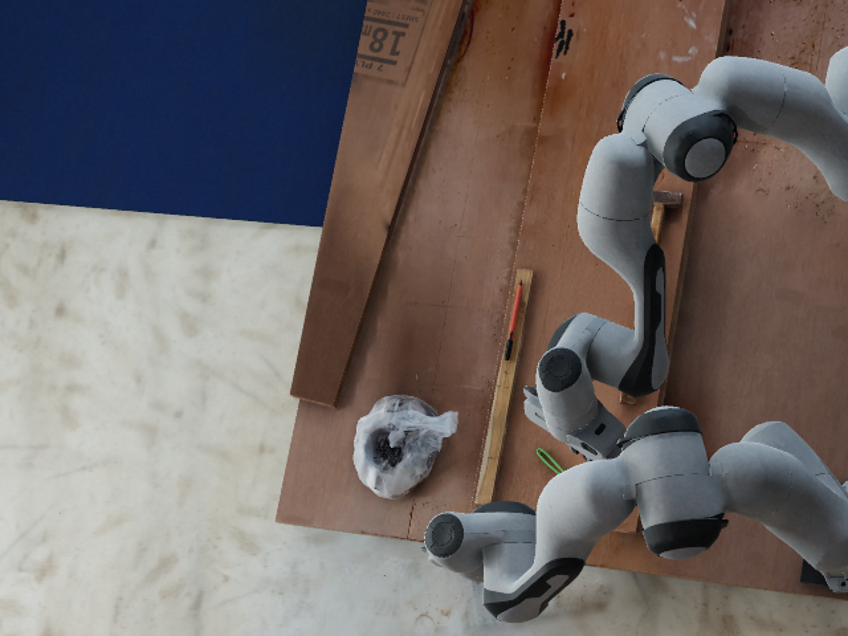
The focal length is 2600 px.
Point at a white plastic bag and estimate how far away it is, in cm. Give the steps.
Pixel: (396, 453)
Opposite edges: (367, 487), (424, 401)
Apparent size = sqrt((424 - 367)^2 + (487 - 401)^2) = 103 px
Actual size ≈ 18.1 cm
Distance from the camera = focal length * actual size / apparent size = 2600 * 18.1 / 103 = 456.9 cm
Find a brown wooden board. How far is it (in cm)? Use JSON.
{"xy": [403, 47], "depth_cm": 479.4}
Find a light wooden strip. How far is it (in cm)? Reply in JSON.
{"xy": [498, 440], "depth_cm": 448.5}
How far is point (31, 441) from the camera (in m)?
4.986
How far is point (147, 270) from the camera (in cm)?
499.6
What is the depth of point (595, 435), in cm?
412.8
